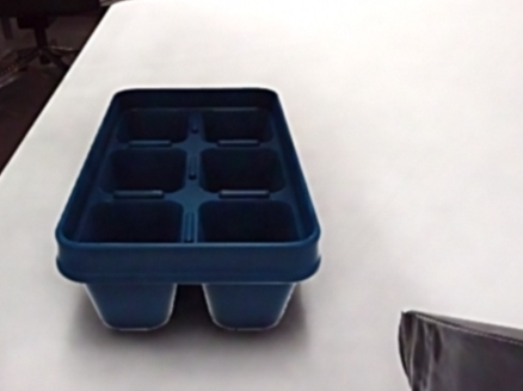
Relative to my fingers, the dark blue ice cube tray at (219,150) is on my right.
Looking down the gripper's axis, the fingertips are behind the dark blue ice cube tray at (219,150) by 0.09m.
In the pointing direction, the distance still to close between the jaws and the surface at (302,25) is 0.37m.
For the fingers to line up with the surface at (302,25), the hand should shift 0.09m right.
